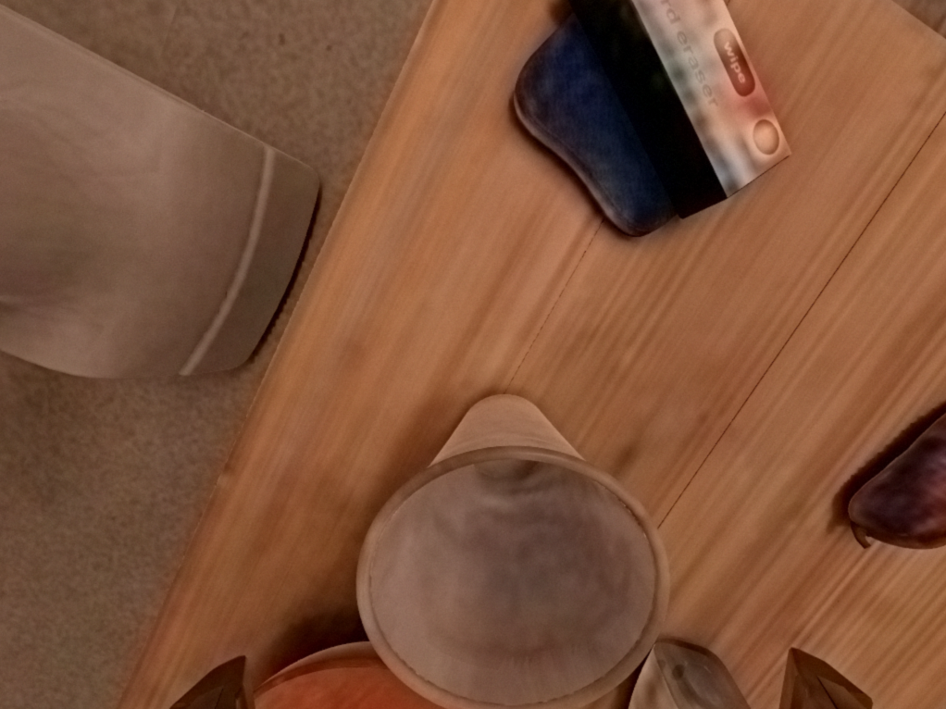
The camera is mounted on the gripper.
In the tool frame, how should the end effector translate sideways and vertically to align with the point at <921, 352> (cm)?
The alignment correction needed for the point at <921, 352> in the end effector's frame is 27.7 cm to the right and 6.5 cm up.
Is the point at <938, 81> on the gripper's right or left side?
From what I can see, right.
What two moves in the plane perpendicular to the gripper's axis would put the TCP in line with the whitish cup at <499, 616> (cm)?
You'd move 0.5 cm to the left and 3.7 cm down.
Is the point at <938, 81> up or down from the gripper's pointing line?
In the end effector's frame, the vertical direction toward the point at <938, 81> is up.
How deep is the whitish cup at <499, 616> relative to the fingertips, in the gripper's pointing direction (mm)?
44 mm or so.
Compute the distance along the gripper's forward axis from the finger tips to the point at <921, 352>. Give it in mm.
That'd be 141 mm.
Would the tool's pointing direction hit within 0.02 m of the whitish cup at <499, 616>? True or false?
false
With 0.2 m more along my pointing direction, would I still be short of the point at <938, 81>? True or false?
false
